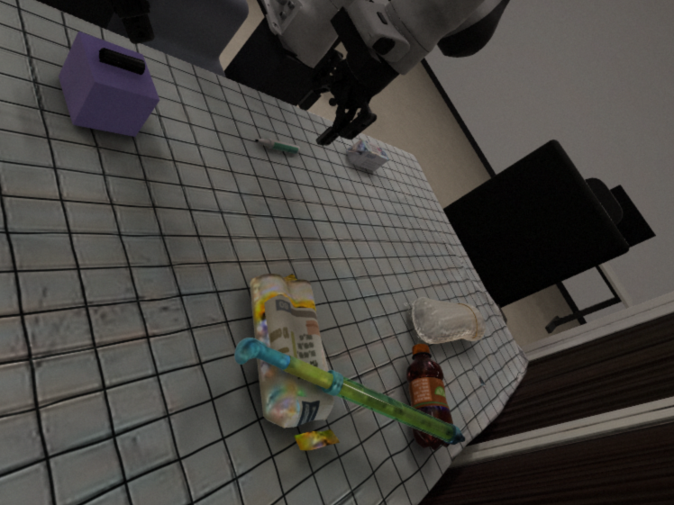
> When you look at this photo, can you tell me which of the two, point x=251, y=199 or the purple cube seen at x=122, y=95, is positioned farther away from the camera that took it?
My answer is point x=251, y=199.
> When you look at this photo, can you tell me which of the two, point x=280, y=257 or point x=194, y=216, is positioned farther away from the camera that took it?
My answer is point x=280, y=257.
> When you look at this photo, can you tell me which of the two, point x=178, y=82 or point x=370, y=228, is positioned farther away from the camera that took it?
My answer is point x=370, y=228.
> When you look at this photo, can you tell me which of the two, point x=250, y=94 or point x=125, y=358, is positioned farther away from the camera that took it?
My answer is point x=250, y=94.
